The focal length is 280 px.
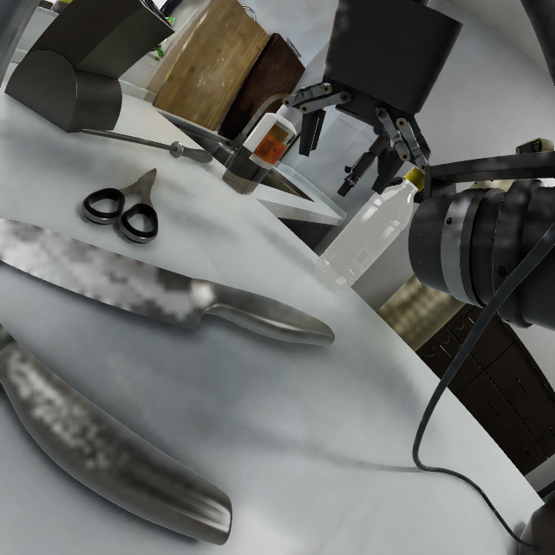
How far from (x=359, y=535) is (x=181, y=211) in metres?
0.325

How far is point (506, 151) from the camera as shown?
95.5 centimetres

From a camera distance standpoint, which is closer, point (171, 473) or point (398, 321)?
point (171, 473)

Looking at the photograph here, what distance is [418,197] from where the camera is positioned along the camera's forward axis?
1.002m

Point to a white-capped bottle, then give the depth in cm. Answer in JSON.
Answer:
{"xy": [281, 133], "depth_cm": 42.3}

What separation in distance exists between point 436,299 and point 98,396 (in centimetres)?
66.5

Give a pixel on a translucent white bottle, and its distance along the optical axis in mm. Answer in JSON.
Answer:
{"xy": [375, 225], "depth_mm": 348}

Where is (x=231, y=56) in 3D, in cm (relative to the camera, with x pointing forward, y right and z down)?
(76.1, -16.1, -78.0)

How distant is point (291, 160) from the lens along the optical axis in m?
1.333

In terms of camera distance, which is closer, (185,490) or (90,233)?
(185,490)

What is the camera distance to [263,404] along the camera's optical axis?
159 mm

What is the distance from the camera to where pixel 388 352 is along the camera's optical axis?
36.2cm

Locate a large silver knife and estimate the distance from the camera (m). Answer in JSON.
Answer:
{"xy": [39, 248], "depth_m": 0.121}

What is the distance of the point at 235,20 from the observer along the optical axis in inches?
25.39

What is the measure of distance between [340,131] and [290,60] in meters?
0.469

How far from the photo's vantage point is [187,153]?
1.407 feet

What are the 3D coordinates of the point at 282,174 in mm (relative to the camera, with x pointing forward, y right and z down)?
(1175, 21, -454)

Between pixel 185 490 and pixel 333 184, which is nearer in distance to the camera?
pixel 185 490

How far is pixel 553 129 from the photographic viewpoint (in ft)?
2.594

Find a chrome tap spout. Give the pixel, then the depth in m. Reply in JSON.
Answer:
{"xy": [279, 95], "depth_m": 0.901}

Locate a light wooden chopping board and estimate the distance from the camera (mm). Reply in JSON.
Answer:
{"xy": [190, 90], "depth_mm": 745}

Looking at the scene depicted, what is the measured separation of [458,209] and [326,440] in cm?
16.4

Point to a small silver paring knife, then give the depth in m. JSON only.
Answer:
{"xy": [155, 479], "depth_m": 0.073}
